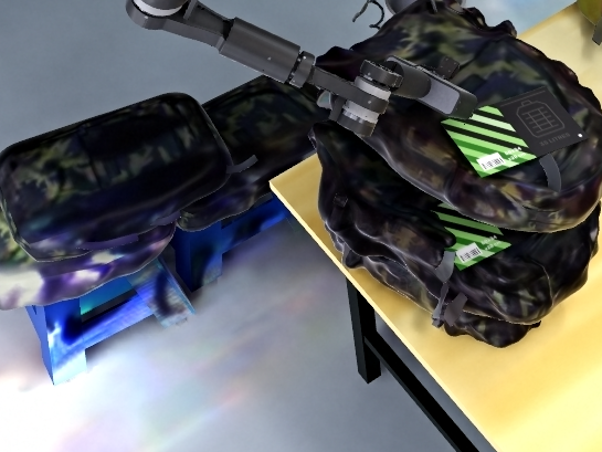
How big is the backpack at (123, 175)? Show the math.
True size ≈ 51.4 cm
Opposite edges: (4, 215), (224, 142)
Size in pixels = √((224 − 4)² + (215 − 142)²) = 232 px
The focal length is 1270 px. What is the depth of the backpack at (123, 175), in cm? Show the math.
Depth = focal length × true size / size in pixels = 1270 × 51.4 / 232 = 281.4 cm
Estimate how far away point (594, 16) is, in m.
2.703
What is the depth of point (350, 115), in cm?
184.6
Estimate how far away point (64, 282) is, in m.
2.856
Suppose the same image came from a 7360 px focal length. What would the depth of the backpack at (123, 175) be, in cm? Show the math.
Depth = focal length × true size / size in pixels = 7360 × 51.4 / 232 = 1630.6 cm
